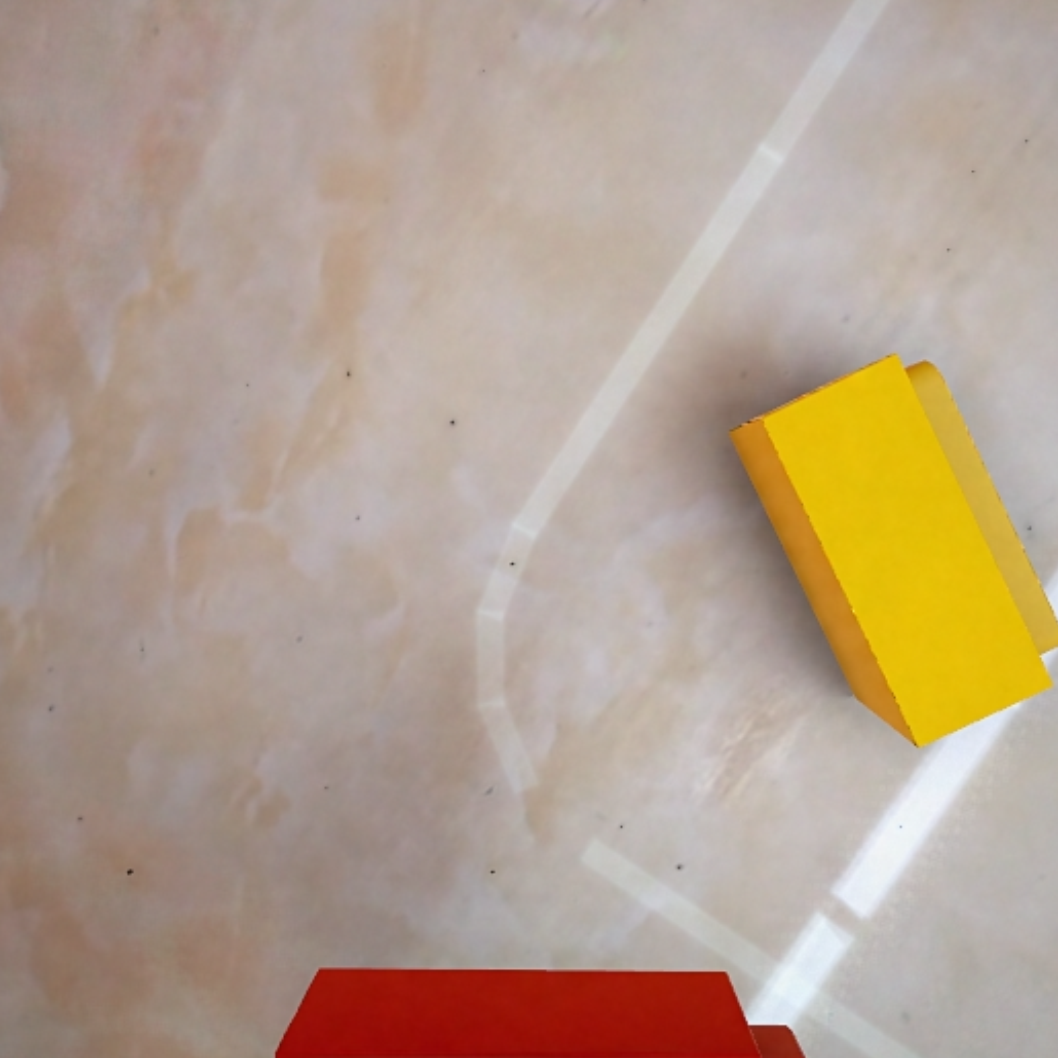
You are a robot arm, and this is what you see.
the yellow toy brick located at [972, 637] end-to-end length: 5 centimeters
